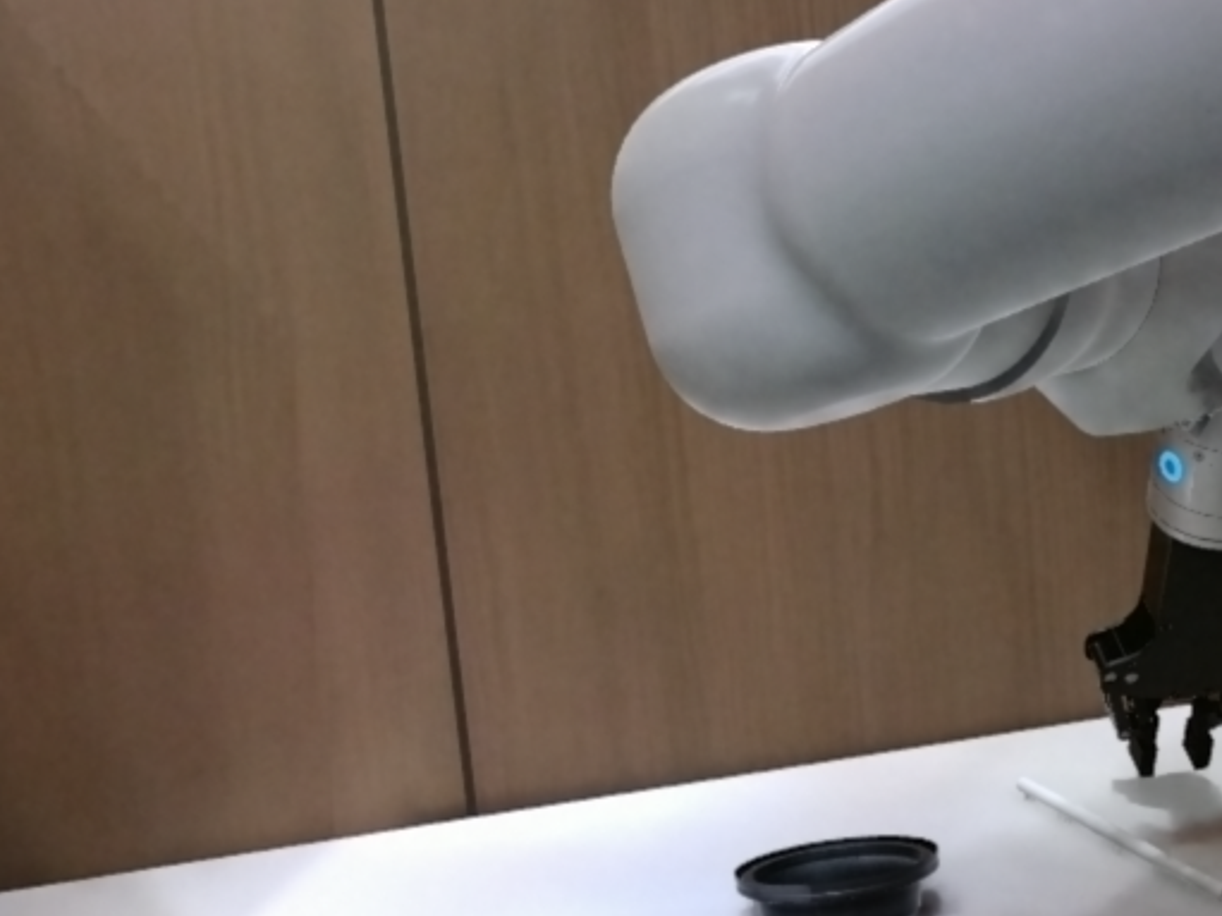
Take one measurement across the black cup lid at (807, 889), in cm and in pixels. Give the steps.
Real span: about 7.8 cm
Opposite edges: (741, 896), (922, 878)
Span in pixels = sqrt((922 - 741)^2 + (896 - 878)^2) = 182 px
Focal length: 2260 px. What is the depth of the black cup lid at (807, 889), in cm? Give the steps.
Depth = focal length * real span / span in pixels = 2260 * 7.8 / 182 = 96.9 cm
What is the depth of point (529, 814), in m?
1.19
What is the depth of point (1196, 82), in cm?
47.6
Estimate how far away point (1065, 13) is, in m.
0.49
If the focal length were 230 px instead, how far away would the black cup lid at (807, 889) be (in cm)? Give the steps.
Depth = focal length * real span / span in pixels = 230 * 7.8 / 182 = 9.9 cm
